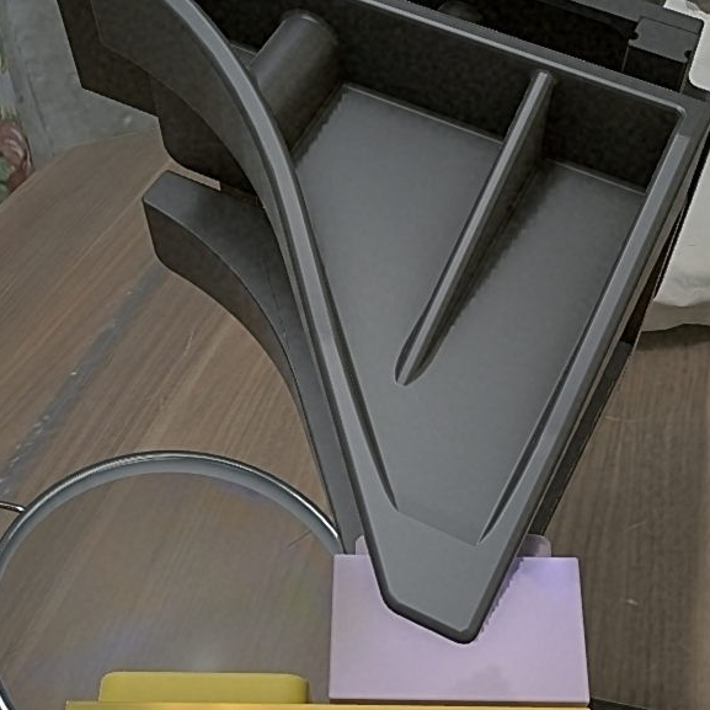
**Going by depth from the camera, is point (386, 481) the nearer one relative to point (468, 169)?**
yes

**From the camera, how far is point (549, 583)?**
14.2 cm

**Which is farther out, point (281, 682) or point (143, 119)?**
point (143, 119)

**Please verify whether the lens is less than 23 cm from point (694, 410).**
no

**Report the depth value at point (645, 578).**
40.3 cm

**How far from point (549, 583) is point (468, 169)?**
6.6 cm

